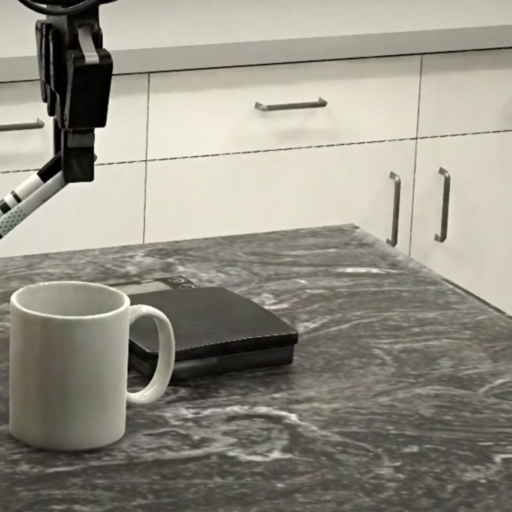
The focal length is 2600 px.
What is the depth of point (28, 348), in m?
1.747
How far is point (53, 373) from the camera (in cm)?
174.3
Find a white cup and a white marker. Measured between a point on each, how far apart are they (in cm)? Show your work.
White cup: pixel (70, 384), depth: about 174.4 cm
White marker: pixel (43, 191), depth: about 179.7 cm
Offset in the image plane: about 13.1 cm
Depth offset = 179.7 - 174.4 = 5.3 cm
Total distance = sqrt(offset in the image plane^2 + depth offset^2) = sqrt(13.1^2 + 5.3^2) = 14.1 cm
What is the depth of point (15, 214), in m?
1.795
